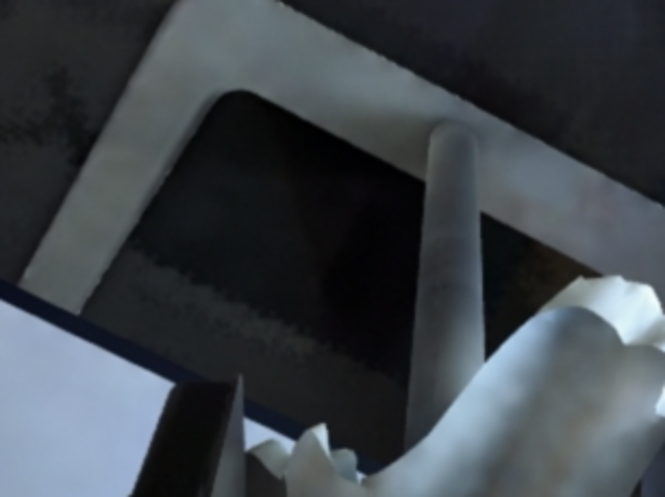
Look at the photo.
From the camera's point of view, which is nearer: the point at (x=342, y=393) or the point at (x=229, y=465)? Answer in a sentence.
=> Of the point at (x=229, y=465) and the point at (x=342, y=393), the one nearer the lens is the point at (x=229, y=465).
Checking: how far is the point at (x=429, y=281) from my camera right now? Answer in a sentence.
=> As far as I can tell, the point at (x=429, y=281) is 66.8cm from the camera.
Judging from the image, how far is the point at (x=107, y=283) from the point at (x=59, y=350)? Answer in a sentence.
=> The straight-line distance between the point at (x=107, y=283) and the point at (x=59, y=350) is 65.0cm.
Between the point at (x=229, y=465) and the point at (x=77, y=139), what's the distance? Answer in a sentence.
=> Measured point to point, the point at (x=229, y=465) and the point at (x=77, y=139) are 84.2cm apart.
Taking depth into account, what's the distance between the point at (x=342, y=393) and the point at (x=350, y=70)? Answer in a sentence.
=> From the point at (x=342, y=393) to the point at (x=350, y=70) it is 22.3cm.
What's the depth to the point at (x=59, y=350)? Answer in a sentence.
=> The point at (x=59, y=350) is at a depth of 34.5cm.
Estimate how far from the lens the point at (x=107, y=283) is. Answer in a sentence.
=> The camera is separated from the point at (x=107, y=283) by 98.9cm.
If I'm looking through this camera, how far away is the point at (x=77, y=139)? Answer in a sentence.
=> Relative to the camera, the point at (x=77, y=139) sits at a depth of 96.6cm.
